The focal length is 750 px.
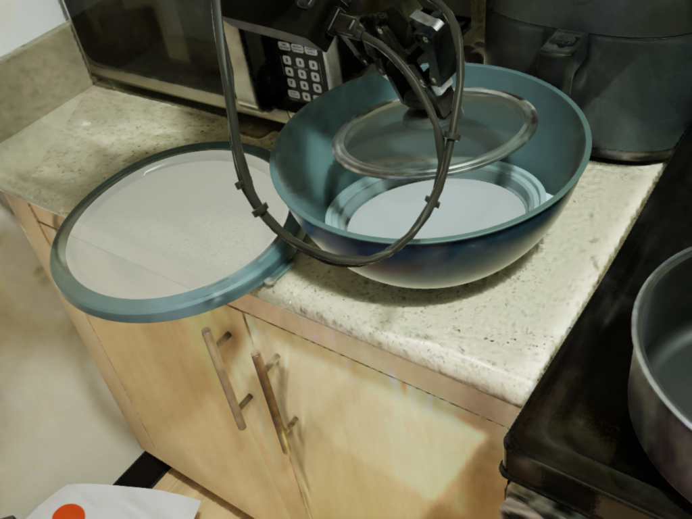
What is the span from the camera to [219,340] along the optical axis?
0.95 meters

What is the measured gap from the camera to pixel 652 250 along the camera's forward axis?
0.66 m

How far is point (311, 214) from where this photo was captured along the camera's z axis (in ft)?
2.46

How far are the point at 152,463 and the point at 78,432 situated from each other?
0.25 m

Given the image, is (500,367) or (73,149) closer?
(500,367)

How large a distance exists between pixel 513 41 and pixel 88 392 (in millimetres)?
999

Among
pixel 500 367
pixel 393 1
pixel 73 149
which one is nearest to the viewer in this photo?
pixel 393 1

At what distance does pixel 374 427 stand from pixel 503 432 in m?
0.20

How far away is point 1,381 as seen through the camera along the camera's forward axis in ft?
3.98

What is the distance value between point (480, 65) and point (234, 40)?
0.28 meters

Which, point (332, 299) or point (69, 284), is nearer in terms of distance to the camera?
point (332, 299)

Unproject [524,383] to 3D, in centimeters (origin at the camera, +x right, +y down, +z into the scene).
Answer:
(15.2, 10.5, 63.3)

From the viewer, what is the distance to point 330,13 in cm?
49.4

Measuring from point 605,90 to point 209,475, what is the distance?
99.6 cm

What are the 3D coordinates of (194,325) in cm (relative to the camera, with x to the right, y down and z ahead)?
(-20.4, 8.9, 100.8)

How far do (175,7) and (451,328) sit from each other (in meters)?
0.54

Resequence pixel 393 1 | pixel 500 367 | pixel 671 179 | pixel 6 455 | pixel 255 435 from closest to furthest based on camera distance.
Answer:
pixel 393 1, pixel 500 367, pixel 671 179, pixel 255 435, pixel 6 455

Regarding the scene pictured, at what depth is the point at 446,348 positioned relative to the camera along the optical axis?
0.67 m

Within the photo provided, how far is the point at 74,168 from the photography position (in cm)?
98.8

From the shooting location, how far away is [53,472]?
53.94 inches

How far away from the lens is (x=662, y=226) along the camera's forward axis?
67.6 centimetres

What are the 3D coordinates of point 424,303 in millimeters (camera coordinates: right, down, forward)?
(75, 42, 717)
